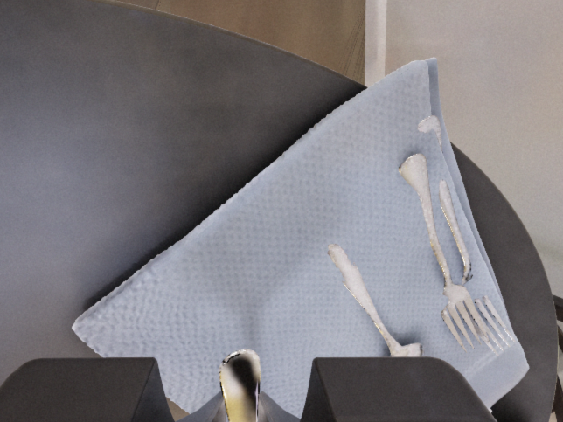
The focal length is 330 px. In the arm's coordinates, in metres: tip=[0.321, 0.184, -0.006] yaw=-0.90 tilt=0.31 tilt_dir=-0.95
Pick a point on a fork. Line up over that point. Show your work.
Fork: at (420, 184)
Where the gripper would land: (216, 328)
Gap right in the picture ≈ 0.124 m
Gap up in the picture ≈ 0.068 m
Picture right, in the arm's axes = (cos(yaw), sin(yaw)) = (cos(-0.90), sin(-0.90)) = (0.622, -0.783)
Picture up, in the arm's axes = (-sin(yaw), cos(yaw)) = (0.783, 0.622)
Move = gap right * picture right + gap up * picture up = 0.124 * (0.622, -0.783) + 0.068 * (0.783, 0.622) = (0.130, -0.055) m
Goal = tip + move = (0.321, 0.184) + (0.130, -0.055) = (0.451, 0.129) m
Distance to move = sqrt(0.130^2 + (-0.055)^2) = 0.141 m
Lined up to begin with (within 0.02 m)? 0.141 >= 0.02, so no
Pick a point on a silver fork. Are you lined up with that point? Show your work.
Silver fork: at (453, 222)
Where the gripper would land: (216, 328)
Gap right in the picture ≈ 0.156 m
Gap up in the picture ≈ 0.039 m
Picture right, in the arm's axes = (cos(yaw), sin(yaw)) = (cos(-0.90), sin(-0.90)) = (0.622, -0.783)
Picture up, in the arm's axes = (-sin(yaw), cos(yaw)) = (0.783, 0.622)
Move = gap right * picture right + gap up * picture up = 0.156 * (0.622, -0.783) + 0.039 * (0.783, 0.622) = (0.128, -0.098) m
Goal = tip + move = (0.321, 0.184) + (0.128, -0.098) = (0.449, 0.086) m
Distance to move = sqrt(0.128^2 + (-0.098)^2) = 0.161 m
Lined up (within 0.02 m)? 0.161 >= 0.02, so no
